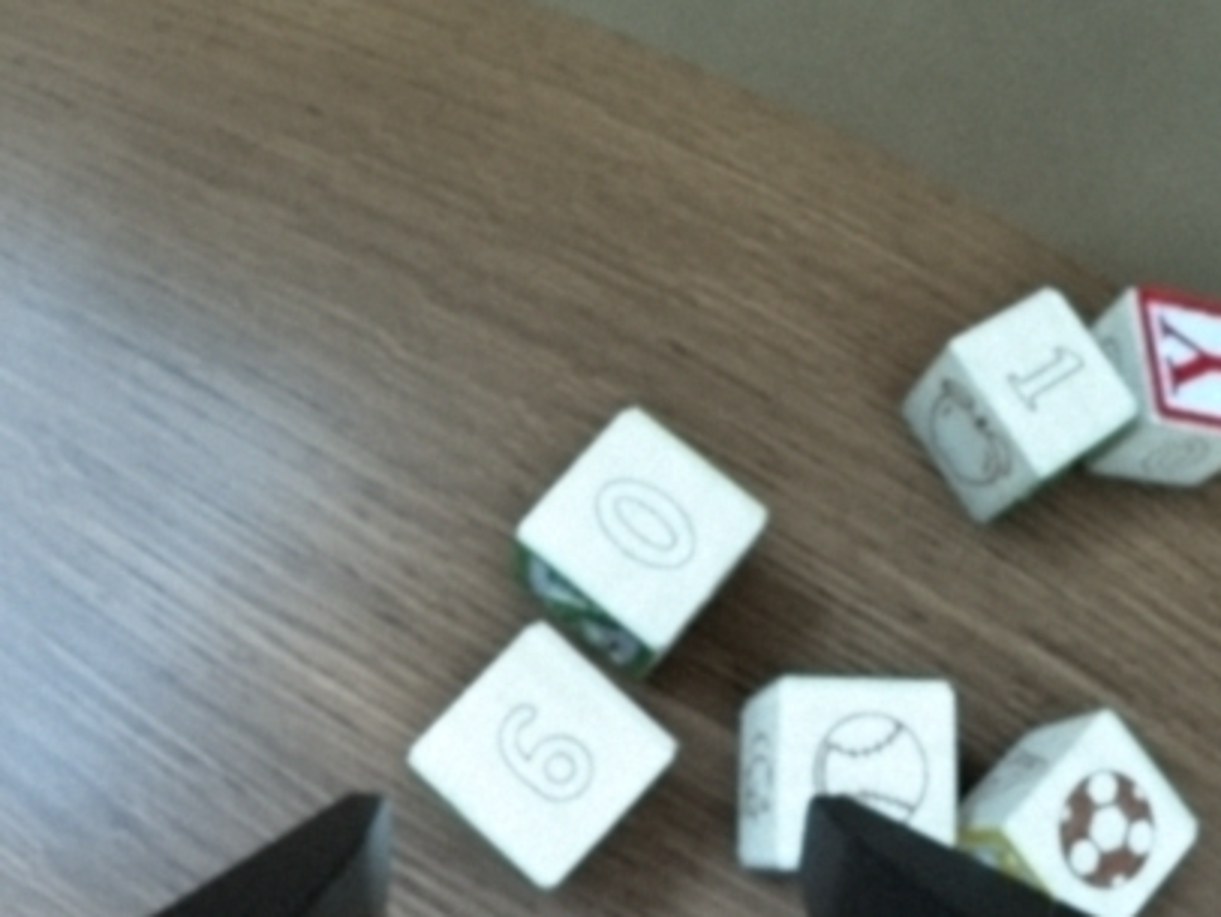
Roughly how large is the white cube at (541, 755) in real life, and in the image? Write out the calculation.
Real size ≈ 3.0 cm
Edge pixels: (475, 826), (609, 682)
Size in pixels = √((609 − 475)² + (826 − 682)²) = 197 px
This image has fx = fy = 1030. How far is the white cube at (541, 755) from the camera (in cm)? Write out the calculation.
Distance from the camera = focal length × real size ÷ size in pixels = 1030 × 3.0 ÷ 197 = 15.7 cm
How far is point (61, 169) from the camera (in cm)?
21.4
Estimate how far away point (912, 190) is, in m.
0.213
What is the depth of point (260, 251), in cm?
20.7
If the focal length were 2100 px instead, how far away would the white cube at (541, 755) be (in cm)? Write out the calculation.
Distance from the camera = focal length × real size ÷ size in pixels = 2100 × 3.0 ÷ 197 = 32.0 cm
